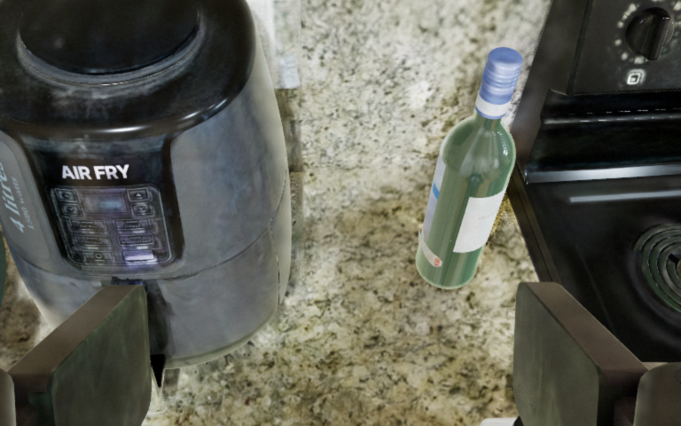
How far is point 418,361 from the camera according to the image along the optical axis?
0.715 meters

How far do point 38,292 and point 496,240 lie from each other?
52.2 cm

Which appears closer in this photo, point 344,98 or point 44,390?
point 44,390

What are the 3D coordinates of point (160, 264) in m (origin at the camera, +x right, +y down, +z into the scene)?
(-0.151, 0.044, 0.555)

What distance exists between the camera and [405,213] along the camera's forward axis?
849 millimetres

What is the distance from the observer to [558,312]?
0.092 m

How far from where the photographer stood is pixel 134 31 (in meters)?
0.506

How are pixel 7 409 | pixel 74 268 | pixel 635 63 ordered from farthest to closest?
1. pixel 635 63
2. pixel 74 268
3. pixel 7 409

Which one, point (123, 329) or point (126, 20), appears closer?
point (123, 329)

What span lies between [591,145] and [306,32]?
0.366 m

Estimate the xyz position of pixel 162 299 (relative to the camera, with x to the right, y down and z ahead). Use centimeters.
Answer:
(-15.6, 7.6, 58.1)

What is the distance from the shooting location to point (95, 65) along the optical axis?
0.481 meters

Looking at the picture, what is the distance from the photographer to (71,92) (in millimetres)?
478

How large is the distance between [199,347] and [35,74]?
0.295m

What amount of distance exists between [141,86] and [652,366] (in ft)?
1.503

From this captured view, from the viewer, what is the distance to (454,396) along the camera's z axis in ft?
2.270

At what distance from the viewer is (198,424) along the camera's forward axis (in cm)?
66.1
